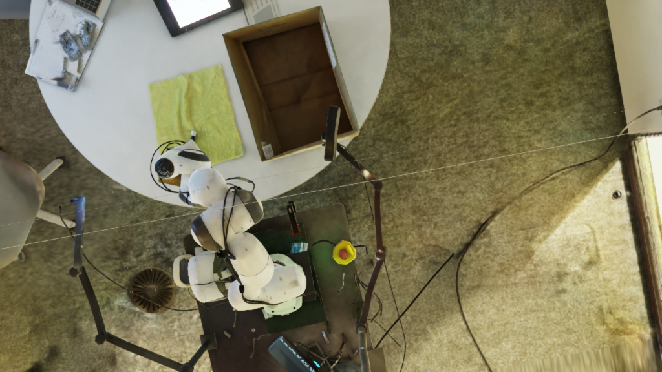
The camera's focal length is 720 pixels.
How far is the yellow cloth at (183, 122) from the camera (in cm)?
270.2
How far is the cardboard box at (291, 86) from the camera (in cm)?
249.4
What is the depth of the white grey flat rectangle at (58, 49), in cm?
268.9
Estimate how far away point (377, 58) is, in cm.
273.2
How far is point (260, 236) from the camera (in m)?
2.697
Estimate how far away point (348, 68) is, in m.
2.734
